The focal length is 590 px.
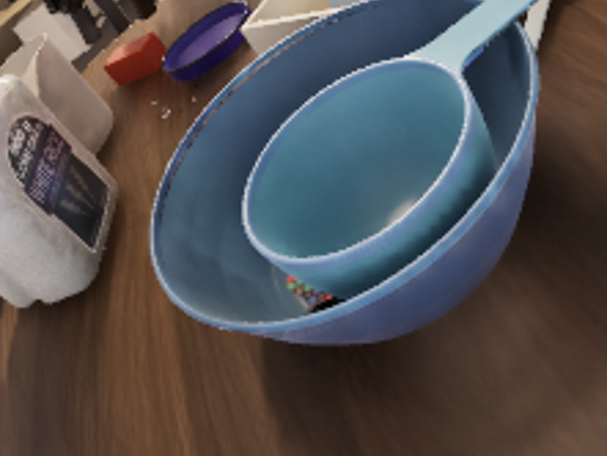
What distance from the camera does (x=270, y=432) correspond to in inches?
9.47

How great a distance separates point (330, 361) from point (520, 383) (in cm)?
8.1

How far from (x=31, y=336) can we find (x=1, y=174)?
0.400 feet

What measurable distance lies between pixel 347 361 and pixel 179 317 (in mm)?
112

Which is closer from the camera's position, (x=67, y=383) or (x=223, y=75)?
(x=67, y=383)

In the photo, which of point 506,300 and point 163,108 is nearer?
point 506,300

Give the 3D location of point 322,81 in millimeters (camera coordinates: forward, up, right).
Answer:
(300, 75, 9)

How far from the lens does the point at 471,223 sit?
0.531 ft

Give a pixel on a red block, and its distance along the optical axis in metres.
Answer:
(141,59), 0.541 metres

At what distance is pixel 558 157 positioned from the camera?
0.24 metres

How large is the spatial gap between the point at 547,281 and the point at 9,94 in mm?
333

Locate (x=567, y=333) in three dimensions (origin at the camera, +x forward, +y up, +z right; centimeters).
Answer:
(19.2, -4.0, 9.0)

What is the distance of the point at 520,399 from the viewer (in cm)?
18.9

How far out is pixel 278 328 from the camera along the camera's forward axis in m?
0.18

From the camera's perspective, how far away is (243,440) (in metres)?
0.25

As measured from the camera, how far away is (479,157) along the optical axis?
0.17 m

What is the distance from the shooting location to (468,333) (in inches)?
8.50
